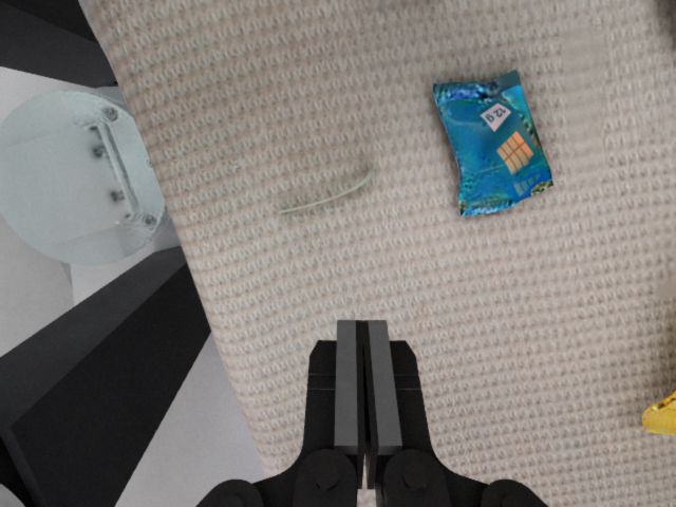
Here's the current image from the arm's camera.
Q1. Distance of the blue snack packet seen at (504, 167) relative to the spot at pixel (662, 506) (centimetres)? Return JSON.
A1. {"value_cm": 33.1}

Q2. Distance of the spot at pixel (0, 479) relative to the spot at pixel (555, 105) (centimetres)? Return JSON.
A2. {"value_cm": 47.8}

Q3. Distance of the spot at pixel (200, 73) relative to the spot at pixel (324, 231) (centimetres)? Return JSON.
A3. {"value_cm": 13.0}

